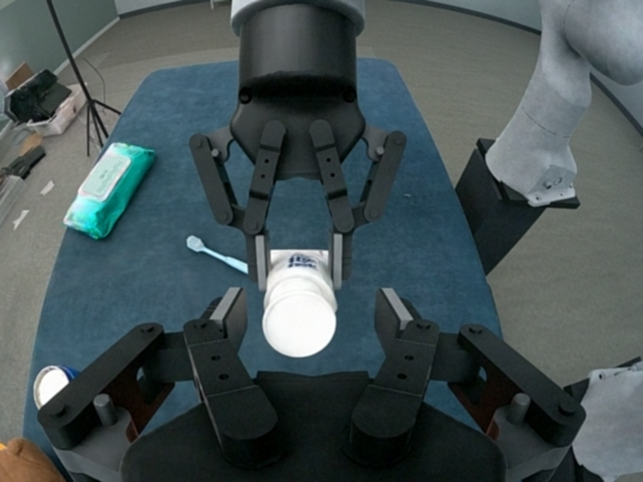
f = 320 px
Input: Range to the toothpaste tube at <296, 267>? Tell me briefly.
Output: Around 160 mm.
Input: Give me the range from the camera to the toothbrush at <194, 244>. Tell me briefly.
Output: I'd say 433 mm.
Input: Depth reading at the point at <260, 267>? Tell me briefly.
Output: That's 199 mm.
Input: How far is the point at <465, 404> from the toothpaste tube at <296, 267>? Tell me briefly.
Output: I'd say 100 mm.
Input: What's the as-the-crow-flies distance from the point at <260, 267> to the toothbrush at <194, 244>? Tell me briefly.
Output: They're about 273 mm apart.
